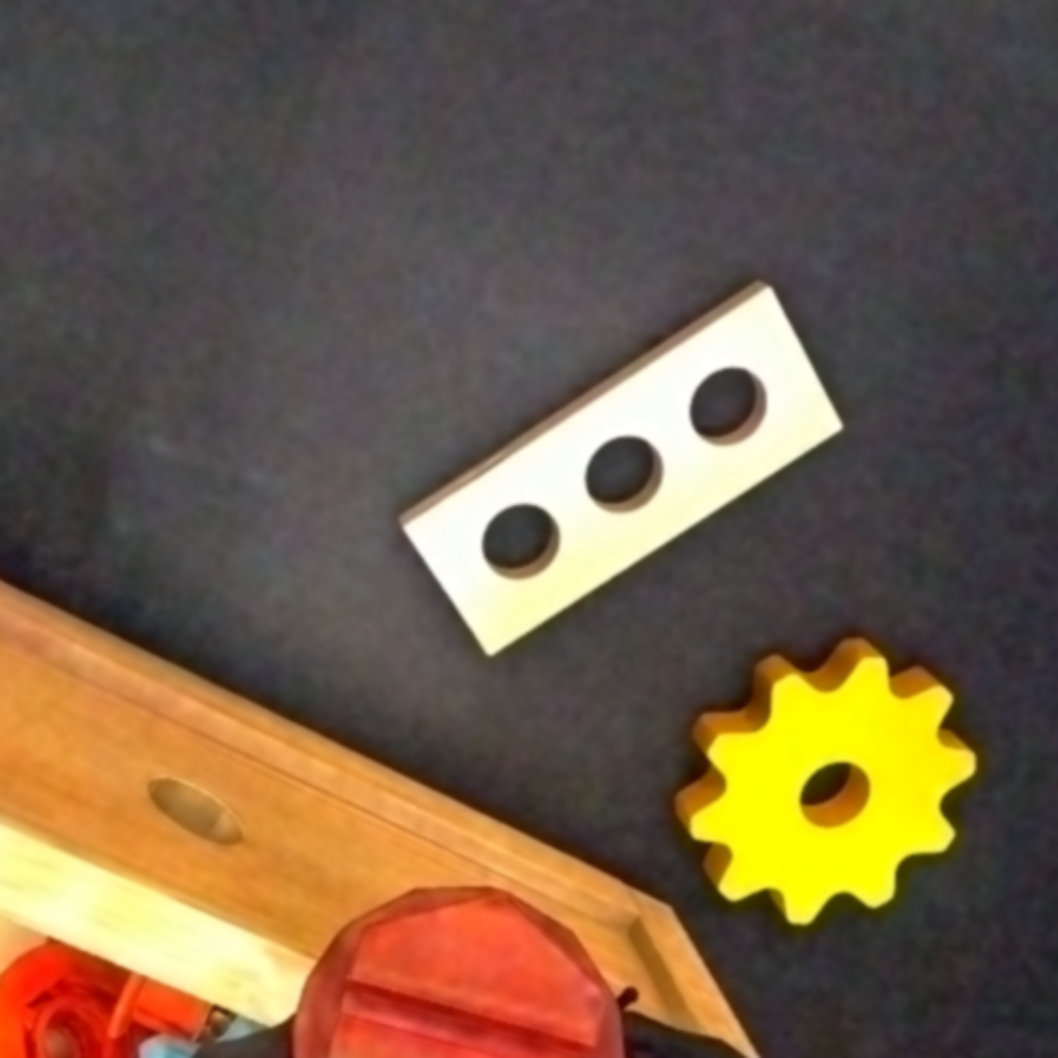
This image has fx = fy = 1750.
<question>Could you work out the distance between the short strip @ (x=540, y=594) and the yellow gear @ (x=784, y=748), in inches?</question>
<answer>2.1 inches</answer>
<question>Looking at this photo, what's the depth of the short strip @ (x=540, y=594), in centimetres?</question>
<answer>29.2 centimetres</answer>
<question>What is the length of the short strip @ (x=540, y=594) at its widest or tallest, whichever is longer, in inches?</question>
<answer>2.8 inches</answer>
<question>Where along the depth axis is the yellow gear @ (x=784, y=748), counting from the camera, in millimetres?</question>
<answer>309 millimetres</answer>
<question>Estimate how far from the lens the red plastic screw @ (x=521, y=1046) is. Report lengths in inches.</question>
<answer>6.7 inches</answer>
